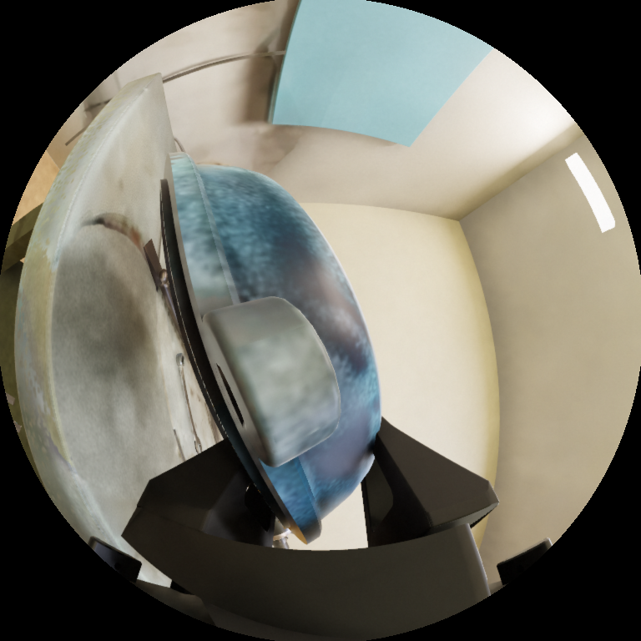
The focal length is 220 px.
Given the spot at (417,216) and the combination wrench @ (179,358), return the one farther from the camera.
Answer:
the spot at (417,216)
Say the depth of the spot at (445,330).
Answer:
~1463 millimetres
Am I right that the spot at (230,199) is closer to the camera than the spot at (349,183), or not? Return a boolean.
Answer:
true
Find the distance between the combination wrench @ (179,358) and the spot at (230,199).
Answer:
~322 millimetres
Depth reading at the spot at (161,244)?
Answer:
~263 millimetres
